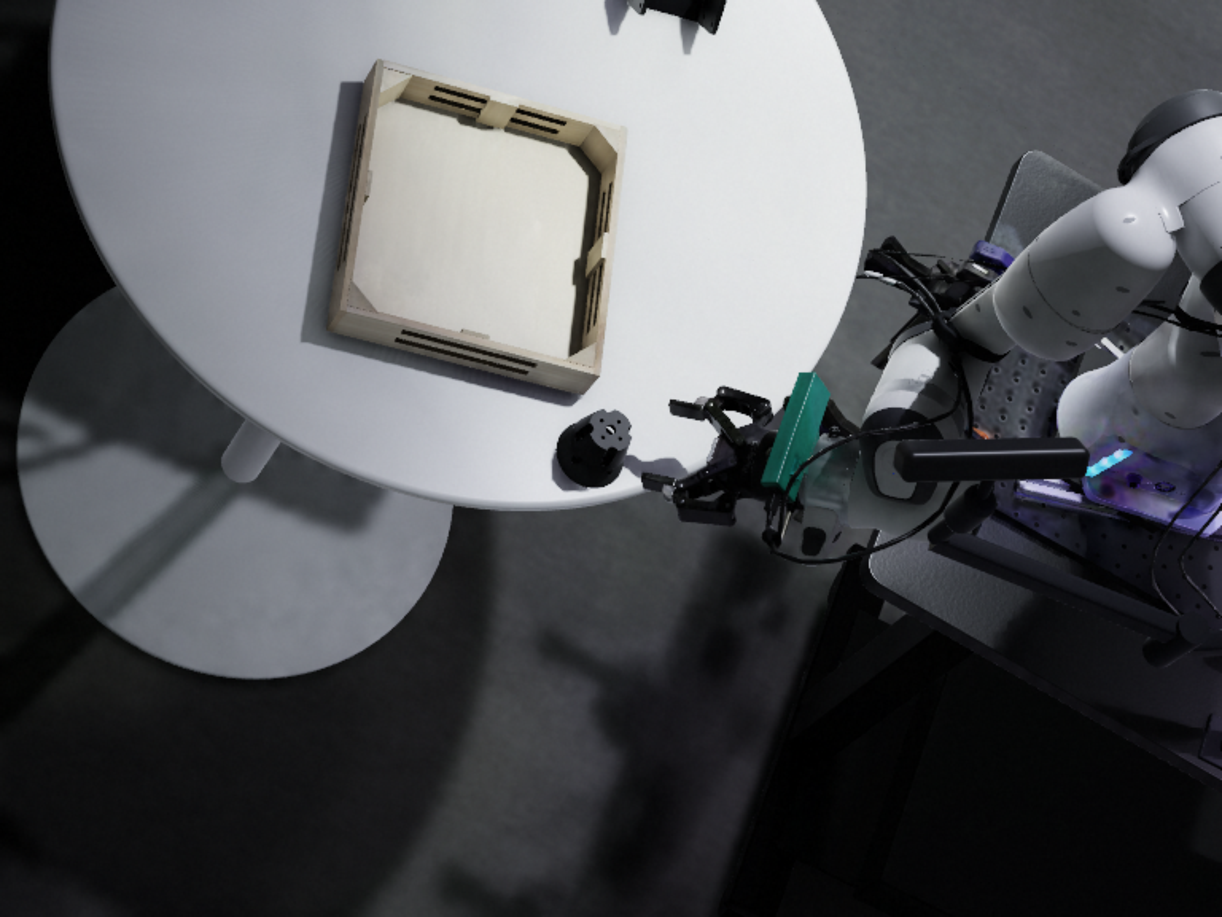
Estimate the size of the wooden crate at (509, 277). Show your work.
Real size ≈ 28.9 cm
Edges: (347, 193), (613, 260)
Size in the image = √((613 - 347)² + (260 - 193)²) = 274 px
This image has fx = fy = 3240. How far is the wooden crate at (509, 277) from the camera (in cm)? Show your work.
Depth = focal length · real size / size in the image = 3240 · 28.9 / 274 = 341.7 cm
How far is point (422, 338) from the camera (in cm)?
329.9
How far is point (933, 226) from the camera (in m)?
4.944
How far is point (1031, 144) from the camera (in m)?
5.069
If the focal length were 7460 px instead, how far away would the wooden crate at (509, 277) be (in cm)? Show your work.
Depth = focal length · real size / size in the image = 7460 · 28.9 / 274 = 786.8 cm
